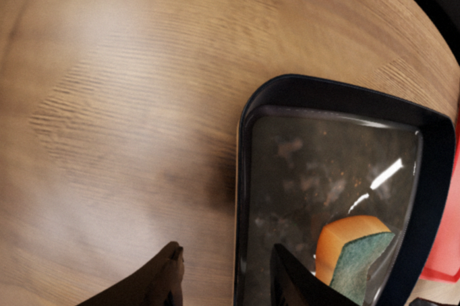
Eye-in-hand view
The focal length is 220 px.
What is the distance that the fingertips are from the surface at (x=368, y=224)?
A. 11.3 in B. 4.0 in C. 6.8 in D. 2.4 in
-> B. 4.0 in
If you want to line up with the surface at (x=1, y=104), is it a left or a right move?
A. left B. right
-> A. left
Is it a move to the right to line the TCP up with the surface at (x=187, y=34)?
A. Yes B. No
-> B. No
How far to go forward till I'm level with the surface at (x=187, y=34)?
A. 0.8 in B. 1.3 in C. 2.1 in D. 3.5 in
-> C. 2.1 in
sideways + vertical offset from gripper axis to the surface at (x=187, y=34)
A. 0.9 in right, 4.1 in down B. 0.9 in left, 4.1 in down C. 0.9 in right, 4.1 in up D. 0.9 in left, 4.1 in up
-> D. 0.9 in left, 4.1 in up
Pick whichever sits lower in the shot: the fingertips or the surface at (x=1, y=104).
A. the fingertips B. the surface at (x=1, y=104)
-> A. the fingertips
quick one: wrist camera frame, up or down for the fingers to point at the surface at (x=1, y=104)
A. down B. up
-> B. up
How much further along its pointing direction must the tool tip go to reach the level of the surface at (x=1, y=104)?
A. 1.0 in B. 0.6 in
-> A. 1.0 in
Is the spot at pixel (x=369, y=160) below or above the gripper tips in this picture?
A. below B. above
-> B. above
